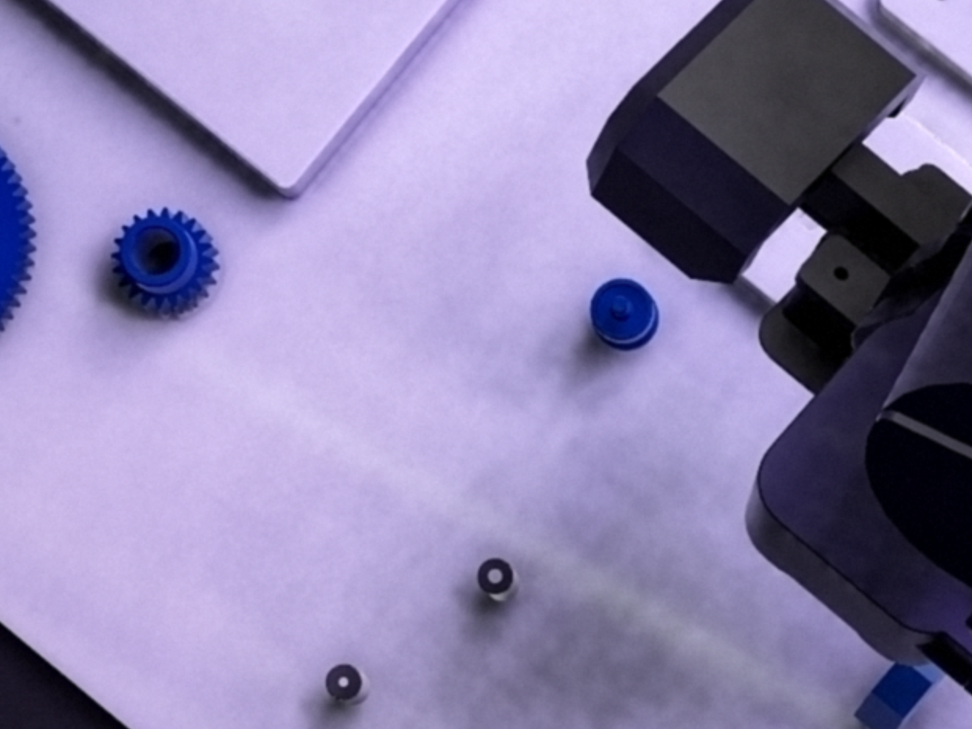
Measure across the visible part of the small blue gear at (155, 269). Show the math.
True size ≈ 2.2 cm
Edge pixels: (128, 293), (203, 228)
Apparent size = sqrt((203 - 128)^2 + (293 - 228)^2) = 99 px
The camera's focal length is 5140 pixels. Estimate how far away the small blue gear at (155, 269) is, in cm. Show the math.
Distance = focal length * true size / apparent size = 5140 * 2.2 / 99 = 114.2 cm
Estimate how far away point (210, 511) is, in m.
1.12
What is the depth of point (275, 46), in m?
1.12
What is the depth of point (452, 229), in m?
1.13
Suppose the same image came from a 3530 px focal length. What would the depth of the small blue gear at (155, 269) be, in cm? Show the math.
Distance = focal length * true size / apparent size = 3530 * 2.2 / 99 = 78.4 cm
